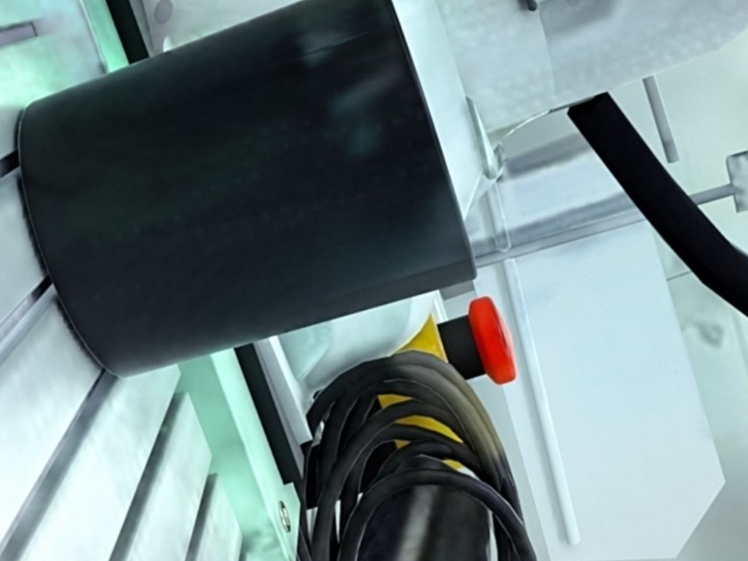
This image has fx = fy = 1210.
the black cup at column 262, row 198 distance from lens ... 291 millimeters.
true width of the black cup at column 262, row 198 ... 100 millimeters.
